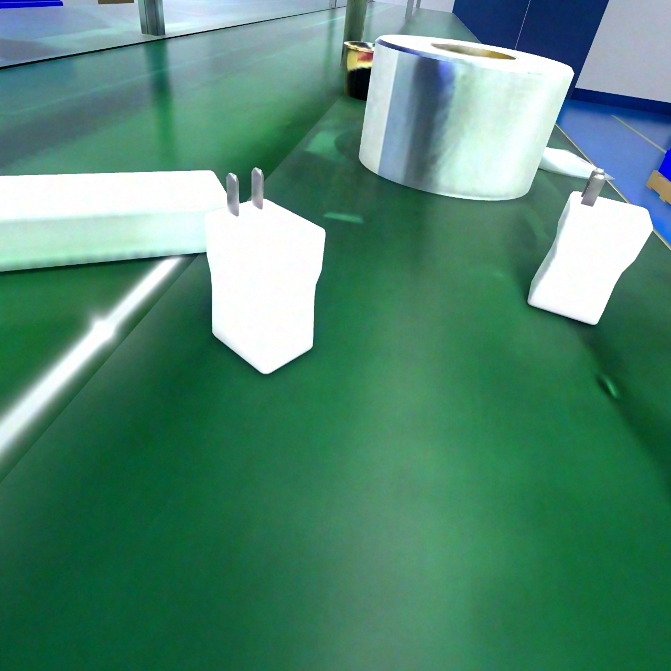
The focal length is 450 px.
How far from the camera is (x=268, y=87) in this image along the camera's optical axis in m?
0.70

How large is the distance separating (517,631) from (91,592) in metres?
0.12

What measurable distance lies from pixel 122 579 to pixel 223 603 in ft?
0.10

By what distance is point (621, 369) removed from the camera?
0.784ft

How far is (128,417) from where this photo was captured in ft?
0.58

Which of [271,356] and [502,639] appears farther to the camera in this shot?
[271,356]

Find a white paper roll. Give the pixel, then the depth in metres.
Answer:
(440, 89), 0.367 metres

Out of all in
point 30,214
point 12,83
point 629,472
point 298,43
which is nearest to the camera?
point 629,472

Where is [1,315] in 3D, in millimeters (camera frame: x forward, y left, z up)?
(217, 159, 9)

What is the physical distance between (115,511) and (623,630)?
16.1 centimetres

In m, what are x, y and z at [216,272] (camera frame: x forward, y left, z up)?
(0.194, 0.051, 0.027)

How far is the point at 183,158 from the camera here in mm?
413

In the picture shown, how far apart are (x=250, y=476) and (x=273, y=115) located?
52.1 cm

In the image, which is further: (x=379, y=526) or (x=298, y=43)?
(x=298, y=43)

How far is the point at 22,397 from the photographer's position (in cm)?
18.1

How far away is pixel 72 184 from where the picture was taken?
26.4 centimetres

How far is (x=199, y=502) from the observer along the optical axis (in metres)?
0.15

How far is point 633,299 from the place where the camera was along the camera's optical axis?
0.986 ft
